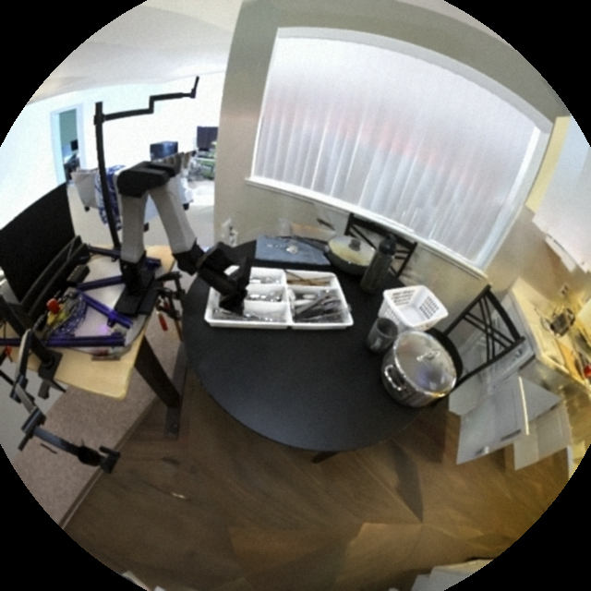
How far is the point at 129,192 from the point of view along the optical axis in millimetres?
367

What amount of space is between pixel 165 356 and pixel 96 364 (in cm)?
95.7

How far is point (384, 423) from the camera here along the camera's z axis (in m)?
0.564

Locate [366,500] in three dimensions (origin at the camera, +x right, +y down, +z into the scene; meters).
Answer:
(0.401, 1.161, 0.878)

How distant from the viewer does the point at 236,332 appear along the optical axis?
28.09 inches

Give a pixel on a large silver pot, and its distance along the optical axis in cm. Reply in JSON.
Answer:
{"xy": [409, 392], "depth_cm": 56.9}

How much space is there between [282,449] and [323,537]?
1.963ft

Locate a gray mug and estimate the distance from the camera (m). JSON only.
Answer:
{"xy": [380, 335], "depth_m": 0.684}

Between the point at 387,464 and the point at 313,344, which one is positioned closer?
the point at 313,344

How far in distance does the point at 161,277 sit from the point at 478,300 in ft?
5.686

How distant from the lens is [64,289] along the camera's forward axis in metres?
0.550

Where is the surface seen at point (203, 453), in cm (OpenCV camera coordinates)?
(-49.8, 85.9, 95.7)

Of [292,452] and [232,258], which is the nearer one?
[232,258]

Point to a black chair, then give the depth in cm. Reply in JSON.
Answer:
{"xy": [517, 340], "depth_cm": 81.1}

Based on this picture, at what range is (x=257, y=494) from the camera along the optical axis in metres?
0.853

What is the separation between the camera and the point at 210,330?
0.699 meters

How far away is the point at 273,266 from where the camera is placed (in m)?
1.004

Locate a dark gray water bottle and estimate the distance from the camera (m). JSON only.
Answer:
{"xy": [376, 273], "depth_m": 0.911}

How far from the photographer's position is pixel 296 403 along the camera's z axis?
58.0cm

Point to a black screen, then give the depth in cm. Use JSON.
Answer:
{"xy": [51, 223], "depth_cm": 44.6}

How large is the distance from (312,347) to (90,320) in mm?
752

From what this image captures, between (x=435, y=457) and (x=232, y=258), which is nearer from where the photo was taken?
(x=232, y=258)
